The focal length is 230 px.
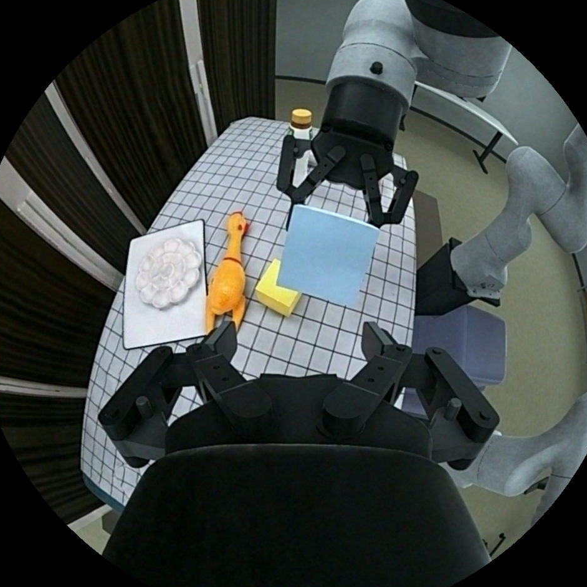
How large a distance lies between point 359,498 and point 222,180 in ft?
2.357

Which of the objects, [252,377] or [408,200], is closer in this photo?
[408,200]

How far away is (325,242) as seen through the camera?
0.175 metres

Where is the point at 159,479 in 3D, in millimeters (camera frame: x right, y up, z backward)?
(-20, -27, -21)

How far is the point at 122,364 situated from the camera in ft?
1.299

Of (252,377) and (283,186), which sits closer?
(283,186)

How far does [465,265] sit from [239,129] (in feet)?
2.986

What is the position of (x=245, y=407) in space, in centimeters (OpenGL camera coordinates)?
(-1.3, -3.1, -5.5)

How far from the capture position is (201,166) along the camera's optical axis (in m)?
0.621

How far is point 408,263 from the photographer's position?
0.521 m

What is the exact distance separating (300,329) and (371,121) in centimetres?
37.9

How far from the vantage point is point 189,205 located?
1.826 ft

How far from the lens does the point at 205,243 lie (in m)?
0.512

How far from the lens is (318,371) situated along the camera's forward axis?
0.421 m

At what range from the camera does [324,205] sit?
572 millimetres

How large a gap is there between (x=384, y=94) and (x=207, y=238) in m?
0.486

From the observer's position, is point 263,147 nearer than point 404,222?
No
